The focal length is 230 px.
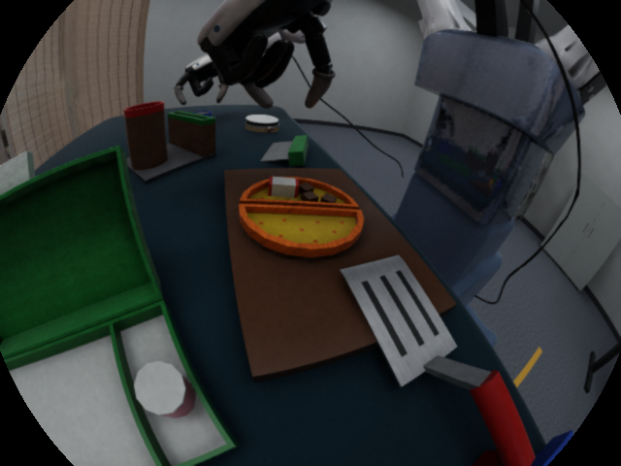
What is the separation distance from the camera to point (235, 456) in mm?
69

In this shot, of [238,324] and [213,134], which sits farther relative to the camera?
[213,134]

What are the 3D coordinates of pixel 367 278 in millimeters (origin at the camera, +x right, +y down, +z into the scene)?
(39, 31, 150)

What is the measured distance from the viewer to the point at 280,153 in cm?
33.7

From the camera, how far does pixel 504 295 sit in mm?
1209

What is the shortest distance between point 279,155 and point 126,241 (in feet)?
0.84

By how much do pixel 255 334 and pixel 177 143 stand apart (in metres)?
0.35

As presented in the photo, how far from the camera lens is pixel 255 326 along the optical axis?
4.61 inches

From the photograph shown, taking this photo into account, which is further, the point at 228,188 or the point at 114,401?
the point at 228,188

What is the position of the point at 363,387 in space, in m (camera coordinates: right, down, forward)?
(0.031, 0.090, 0.110)

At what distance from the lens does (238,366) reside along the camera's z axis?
0.11m

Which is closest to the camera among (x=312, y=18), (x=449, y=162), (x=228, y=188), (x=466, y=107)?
(x=312, y=18)

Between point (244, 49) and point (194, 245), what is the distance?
0.17 metres

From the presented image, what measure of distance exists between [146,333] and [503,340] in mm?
1599

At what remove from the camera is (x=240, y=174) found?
25.1cm

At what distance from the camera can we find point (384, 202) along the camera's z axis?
189.4 centimetres

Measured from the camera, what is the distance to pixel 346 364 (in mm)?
121
